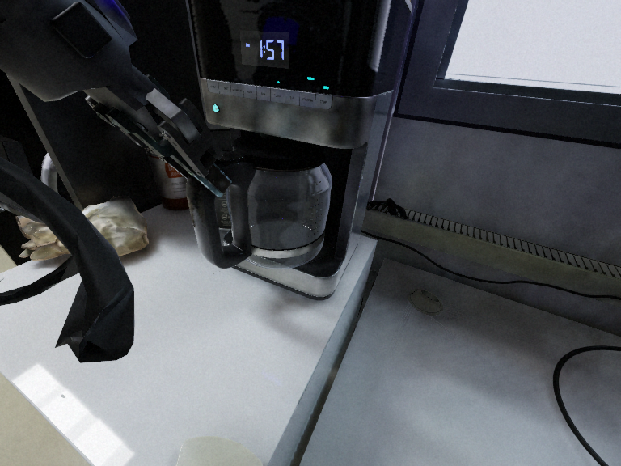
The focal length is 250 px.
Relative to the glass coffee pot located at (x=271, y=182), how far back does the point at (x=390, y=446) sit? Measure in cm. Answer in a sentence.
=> The front-to-back separation from the glass coffee pot located at (x=271, y=182) back to the point at (x=390, y=446) is 6.0 cm.
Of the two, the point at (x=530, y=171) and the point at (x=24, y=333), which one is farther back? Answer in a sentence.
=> Comparing how far the point at (x=530, y=171) and the point at (x=24, y=333) are from the camera, the farther is the point at (x=530, y=171).
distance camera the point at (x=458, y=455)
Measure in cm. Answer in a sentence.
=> As far as I can tell, the point at (x=458, y=455) is 34.1 cm from the camera.
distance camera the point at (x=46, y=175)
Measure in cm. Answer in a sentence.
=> The range from the camera to the point at (x=46, y=175) is 47.0 cm.
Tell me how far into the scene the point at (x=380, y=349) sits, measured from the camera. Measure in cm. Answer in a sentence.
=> Along the camera's viewing axis, the point at (x=380, y=349) is 46.0 cm out.
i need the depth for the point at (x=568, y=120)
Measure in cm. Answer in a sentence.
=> The distance from the camera to the point at (x=568, y=120) is 41.2 cm.
